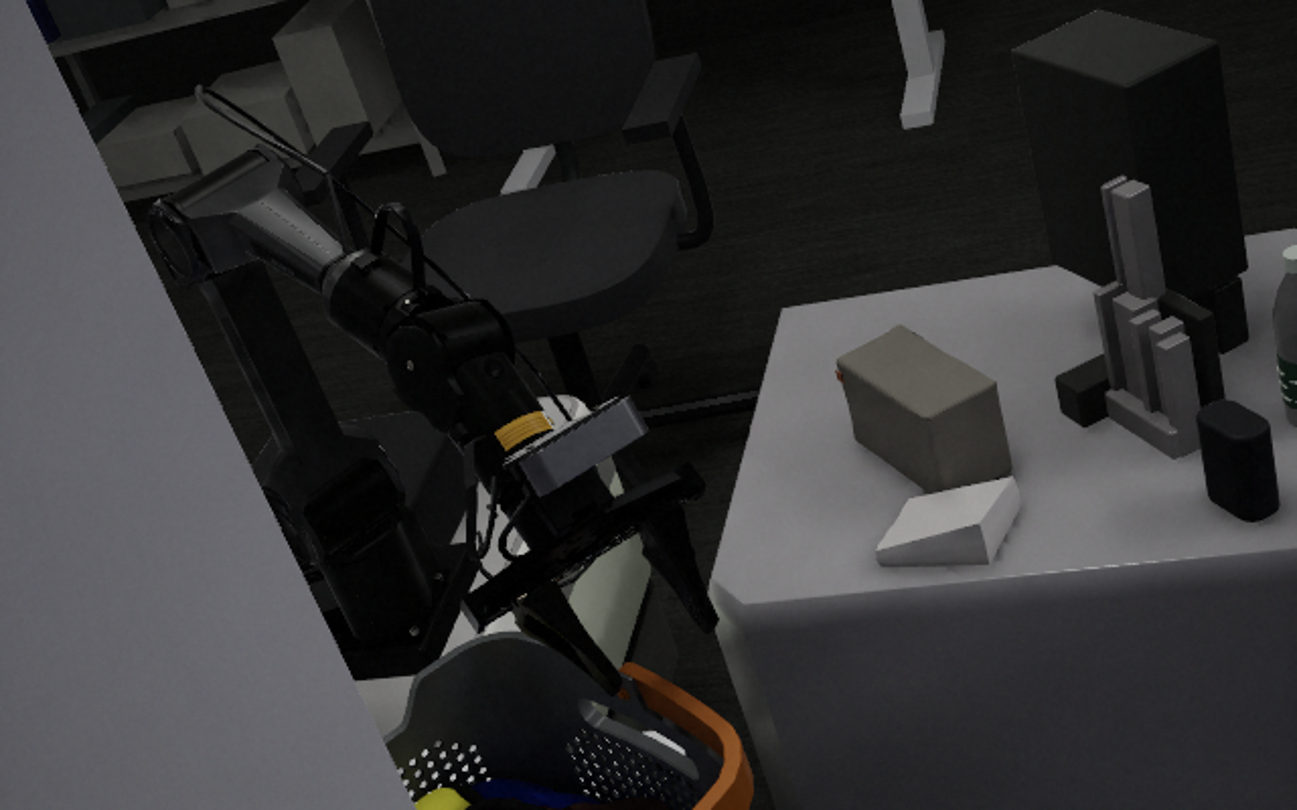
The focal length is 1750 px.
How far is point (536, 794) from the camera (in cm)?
116.0
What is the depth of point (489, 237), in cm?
292.0
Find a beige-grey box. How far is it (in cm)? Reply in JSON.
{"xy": [957, 434], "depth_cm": 179.8}
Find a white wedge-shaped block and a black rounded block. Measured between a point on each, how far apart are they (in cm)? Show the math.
White wedge-shaped block: at (919, 541), depth ~ 174.1 cm
Black rounded block: at (1229, 424), depth ~ 164.2 cm
Offset across the image ~ 30.0 cm
Depth offset = 174.1 - 164.2 = 9.9 cm
Distance = sqrt(offset across the image**2 + depth offset**2) = sqrt(30.0**2 + 9.9**2) = 31.6 cm
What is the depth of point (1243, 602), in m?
1.653
